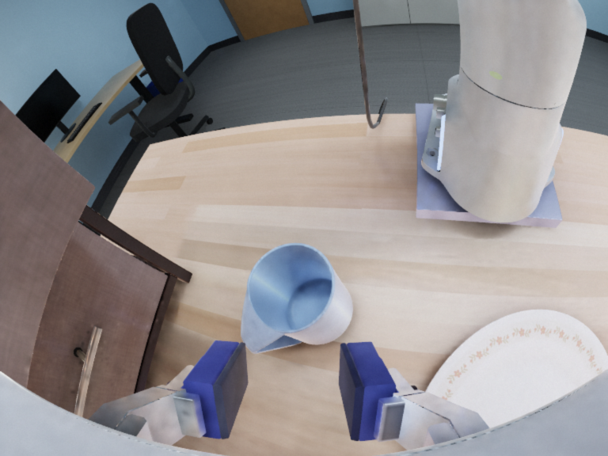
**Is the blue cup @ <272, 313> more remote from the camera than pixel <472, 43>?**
Yes

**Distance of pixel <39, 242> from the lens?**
About 9.0cm

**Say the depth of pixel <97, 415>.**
About 4.0cm

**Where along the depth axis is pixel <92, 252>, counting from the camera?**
About 24.0cm

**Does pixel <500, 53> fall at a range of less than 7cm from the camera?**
No

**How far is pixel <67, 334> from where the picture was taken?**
About 20.4cm

